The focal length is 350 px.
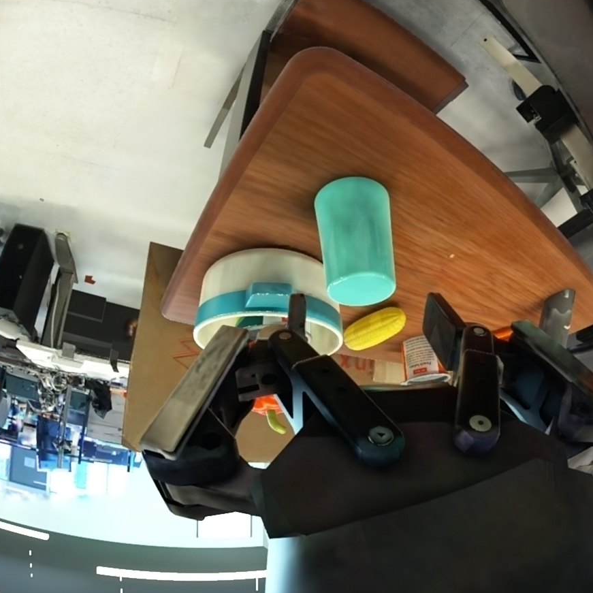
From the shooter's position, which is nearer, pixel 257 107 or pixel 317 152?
pixel 317 152

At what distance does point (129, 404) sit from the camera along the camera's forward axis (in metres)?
0.378

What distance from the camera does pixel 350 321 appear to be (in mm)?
400

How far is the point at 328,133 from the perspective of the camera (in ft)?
0.562

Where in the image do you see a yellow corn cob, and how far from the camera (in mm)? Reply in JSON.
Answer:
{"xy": [370, 326], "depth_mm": 358}

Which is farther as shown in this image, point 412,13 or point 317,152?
point 412,13

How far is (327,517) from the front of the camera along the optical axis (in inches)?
2.34

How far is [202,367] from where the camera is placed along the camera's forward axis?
9.9 centimetres

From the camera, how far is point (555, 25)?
3.76 inches

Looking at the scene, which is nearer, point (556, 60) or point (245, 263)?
point (556, 60)

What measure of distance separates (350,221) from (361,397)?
122mm

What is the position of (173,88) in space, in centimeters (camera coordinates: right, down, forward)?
(-36.0, -60.4, 84.0)

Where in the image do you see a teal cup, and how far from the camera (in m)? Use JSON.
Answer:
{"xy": [359, 250], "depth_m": 0.178}

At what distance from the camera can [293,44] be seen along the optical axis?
680mm

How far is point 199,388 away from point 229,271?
0.566 ft

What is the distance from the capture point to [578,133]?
179mm

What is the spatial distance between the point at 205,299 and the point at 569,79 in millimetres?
287

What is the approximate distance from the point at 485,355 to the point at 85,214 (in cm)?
164.7

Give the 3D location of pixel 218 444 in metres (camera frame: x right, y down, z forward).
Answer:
(-0.020, 0.037, 0.080)
